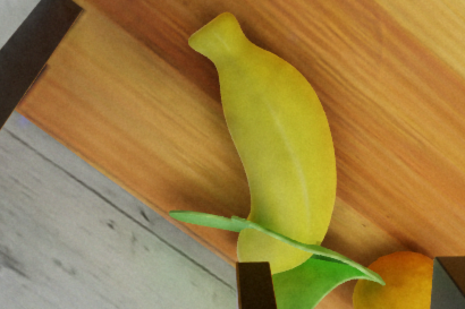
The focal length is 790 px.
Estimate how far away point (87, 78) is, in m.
0.266
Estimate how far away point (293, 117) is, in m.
0.235
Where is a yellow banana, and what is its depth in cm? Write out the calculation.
Position in the image: (262, 84)
Endpoints: (237, 21), (312, 244)
Span in the image = √((312 - 237)² + (244 - 21)²) = 235 px
Actual span ≈ 7.5 cm
Depth = focal length × actual span / span in the image = 790 × 7.5 / 235 = 25.2 cm
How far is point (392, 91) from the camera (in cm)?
25.5
